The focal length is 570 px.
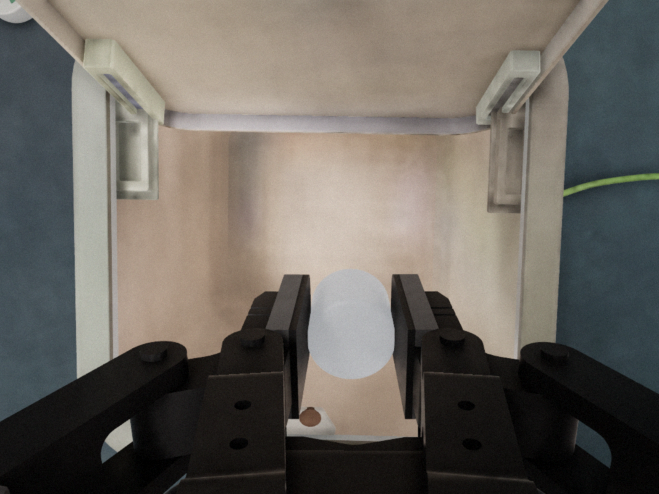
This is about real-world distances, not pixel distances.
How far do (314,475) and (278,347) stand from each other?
0.118 feet

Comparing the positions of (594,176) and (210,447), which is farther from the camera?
(594,176)

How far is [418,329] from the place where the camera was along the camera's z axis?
120 millimetres

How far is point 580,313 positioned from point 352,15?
0.837ft

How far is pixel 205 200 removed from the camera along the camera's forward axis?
28.9 cm

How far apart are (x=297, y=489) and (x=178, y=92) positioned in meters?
0.126

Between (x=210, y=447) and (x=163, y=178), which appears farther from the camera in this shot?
(x=163, y=178)

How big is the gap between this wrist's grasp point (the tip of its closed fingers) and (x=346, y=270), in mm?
19

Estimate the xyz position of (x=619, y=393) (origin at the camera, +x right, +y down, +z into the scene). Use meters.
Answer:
(0.048, 0.024, 0.094)

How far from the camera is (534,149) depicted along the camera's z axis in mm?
155

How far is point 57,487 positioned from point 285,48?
104 millimetres

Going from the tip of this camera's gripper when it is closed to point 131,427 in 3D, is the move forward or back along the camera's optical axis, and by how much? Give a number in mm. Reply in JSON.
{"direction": "back", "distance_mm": 43}

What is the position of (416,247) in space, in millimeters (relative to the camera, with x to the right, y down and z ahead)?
(48, 1, 315)

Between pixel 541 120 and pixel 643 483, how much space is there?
0.099m

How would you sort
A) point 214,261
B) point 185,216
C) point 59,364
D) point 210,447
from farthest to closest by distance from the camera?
1. point 59,364
2. point 214,261
3. point 185,216
4. point 210,447

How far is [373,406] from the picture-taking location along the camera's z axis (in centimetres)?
21.2

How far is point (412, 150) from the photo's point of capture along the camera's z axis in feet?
1.023

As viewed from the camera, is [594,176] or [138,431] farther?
[594,176]

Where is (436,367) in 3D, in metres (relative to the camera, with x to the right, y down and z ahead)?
(0.020, 0.022, 0.103)

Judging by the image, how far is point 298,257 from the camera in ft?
1.046

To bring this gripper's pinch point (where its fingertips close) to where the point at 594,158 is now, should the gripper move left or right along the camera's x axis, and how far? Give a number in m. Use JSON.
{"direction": "right", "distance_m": 0.140}

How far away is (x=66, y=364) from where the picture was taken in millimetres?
331

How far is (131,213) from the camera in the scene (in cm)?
19.7

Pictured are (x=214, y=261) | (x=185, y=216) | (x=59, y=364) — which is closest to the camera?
(x=185, y=216)

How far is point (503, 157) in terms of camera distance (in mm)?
163

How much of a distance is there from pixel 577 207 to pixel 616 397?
0.244m

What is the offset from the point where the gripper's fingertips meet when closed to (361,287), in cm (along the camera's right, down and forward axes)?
(0.3, -0.8, 0.3)
